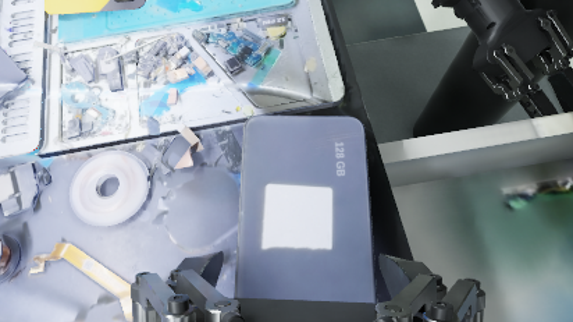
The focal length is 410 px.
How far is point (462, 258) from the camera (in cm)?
37.5
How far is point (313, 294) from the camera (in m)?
0.23
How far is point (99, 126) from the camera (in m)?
0.29
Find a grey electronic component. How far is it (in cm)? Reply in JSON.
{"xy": [21, 184], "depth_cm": 27.9}
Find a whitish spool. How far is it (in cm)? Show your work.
Position in the image: (139, 180)
Edges: (79, 218), (140, 157)
Span in the image = √((140 - 79)² + (218 - 157)²) = 86 px
Actual span ≈ 5.5 cm
Distance = focal length · actual span / span in the image = 410 · 5.5 / 86 = 26.2 cm
